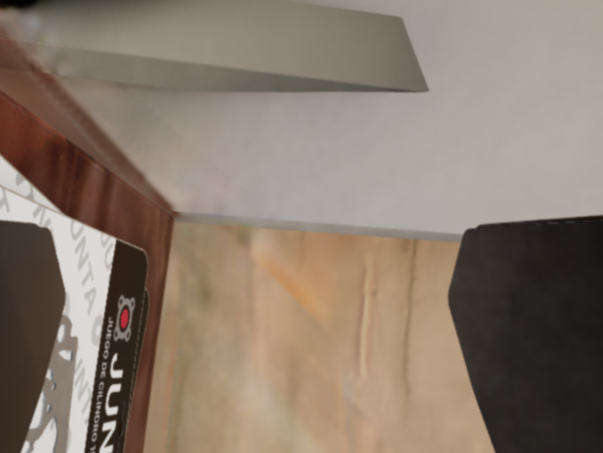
**Question:** Am I right that the point at x=93, y=442 is closer to the camera than the point at x=55, y=213, or not?
[A] Yes
[B] No
**Answer:** B

**Question:** Which is the more distant of the point at x=137, y=211 and the point at x=595, y=401?
[A] the point at x=595, y=401
[B] the point at x=137, y=211
**Answer:** B

**Question:** Less than 20cm between the lens and the point at x=8, y=209?
[A] No
[B] Yes
**Answer:** A

**Question:** How far is the point at x=533, y=307 from me, looking through this camera?
[A] 11.0cm
[B] 3.6cm
[C] 6.3cm
**Answer:** C

**Question:** The point at x=128, y=192 — depth?
[A] 25.4cm
[B] 88.0cm
[C] 47.3cm
**Answer:** C

